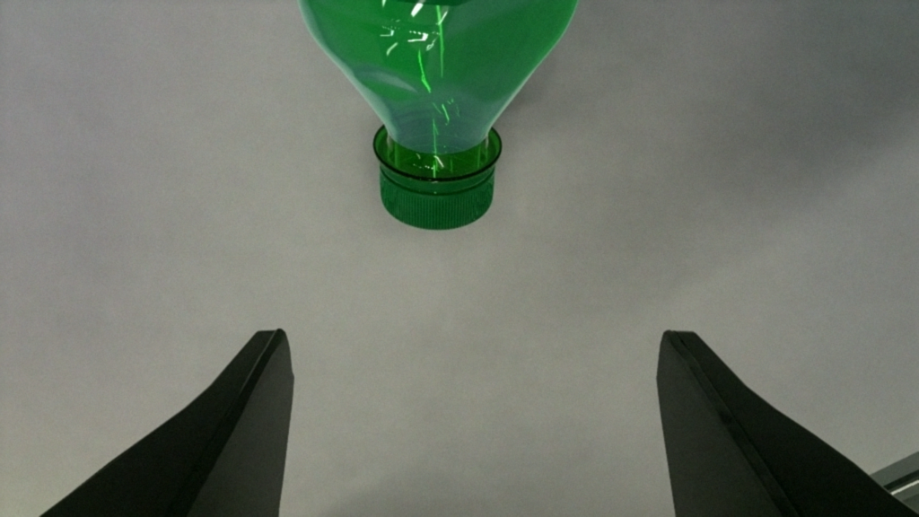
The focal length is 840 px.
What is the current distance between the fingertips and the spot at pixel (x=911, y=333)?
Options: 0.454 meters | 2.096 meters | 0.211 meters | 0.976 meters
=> 0.211 meters
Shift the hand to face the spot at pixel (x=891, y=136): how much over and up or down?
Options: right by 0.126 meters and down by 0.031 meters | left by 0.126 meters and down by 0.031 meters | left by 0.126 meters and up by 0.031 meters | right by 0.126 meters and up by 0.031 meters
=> right by 0.126 meters and up by 0.031 meters
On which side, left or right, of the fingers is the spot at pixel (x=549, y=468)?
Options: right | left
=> right
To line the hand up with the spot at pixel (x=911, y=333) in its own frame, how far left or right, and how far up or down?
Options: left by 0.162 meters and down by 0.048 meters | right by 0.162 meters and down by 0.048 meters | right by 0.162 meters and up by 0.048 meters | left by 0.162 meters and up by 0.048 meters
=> right by 0.162 meters and down by 0.048 meters
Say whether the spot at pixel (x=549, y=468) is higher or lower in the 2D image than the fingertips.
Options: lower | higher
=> lower
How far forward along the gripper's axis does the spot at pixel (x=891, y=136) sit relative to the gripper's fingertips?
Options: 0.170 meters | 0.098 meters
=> 0.098 meters
